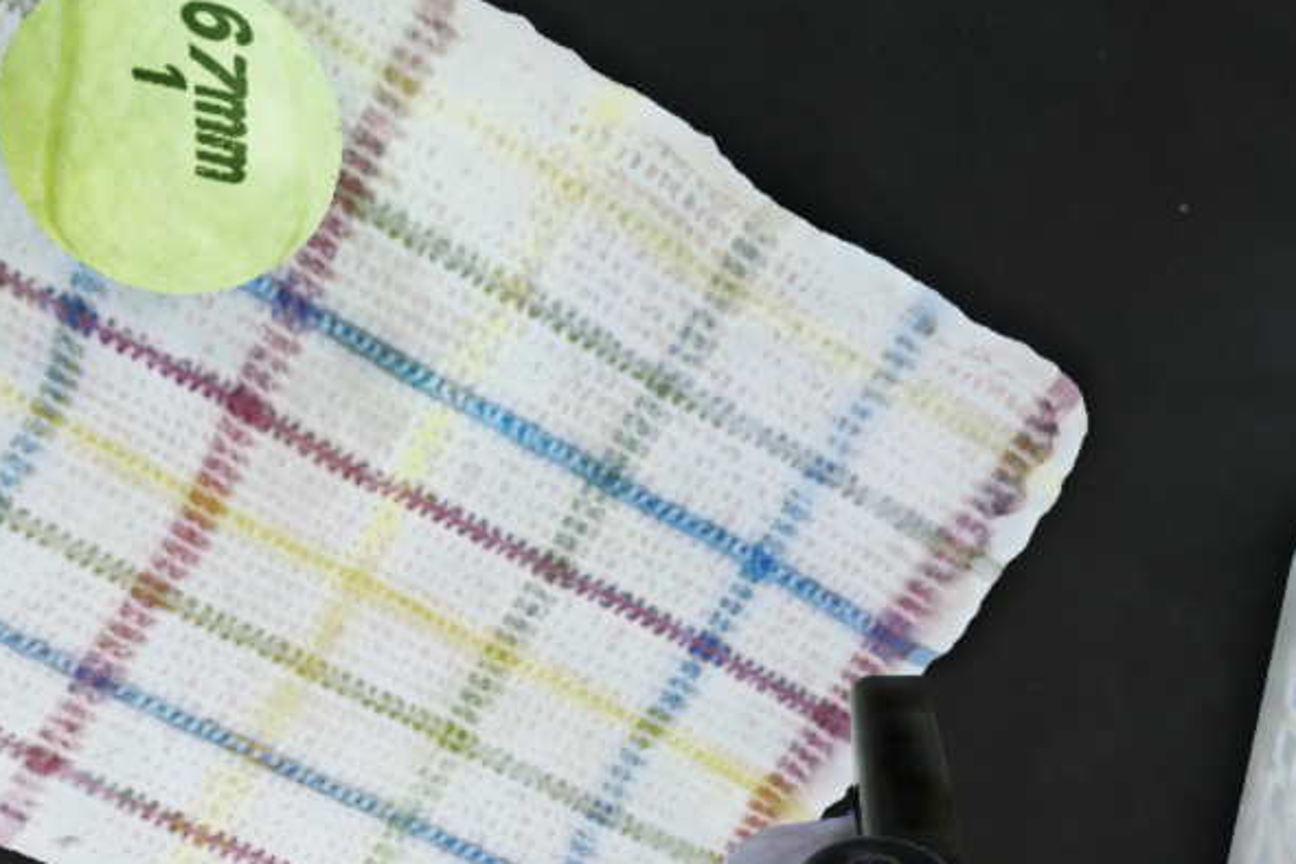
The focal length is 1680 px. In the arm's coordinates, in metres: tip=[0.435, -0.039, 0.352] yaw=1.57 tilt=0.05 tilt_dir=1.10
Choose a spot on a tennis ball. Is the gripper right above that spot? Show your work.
Tennis ball: pixel (178, 99)
Where the gripper would land: (895, 288)
Offset right in the image ~ -0.143 m
Offset up in the image ~ 0.048 m
Image right, in the arm's axes = (cos(yaw), sin(yaw)) = (cos(1.57), sin(1.57)) = (0.001, 1.000)
Image up, in the arm's axes = (-sin(yaw), cos(yaw)) = (-1.000, 0.001)
Move = offset right * image right + offset up * image up = -0.143 * (0.001, 1.000) + 0.048 * (-1.000, 0.001) = (-0.048, -0.143) m
Goal = tip + move = (0.435, -0.039) + (-0.048, -0.143) = (0.387, -0.182) m
Distance to move = sqrt((-0.048)**2 + (-0.143)**2) = 0.151 m
Lined up (within 0.02 m)? 0.151 >= 0.02, so no
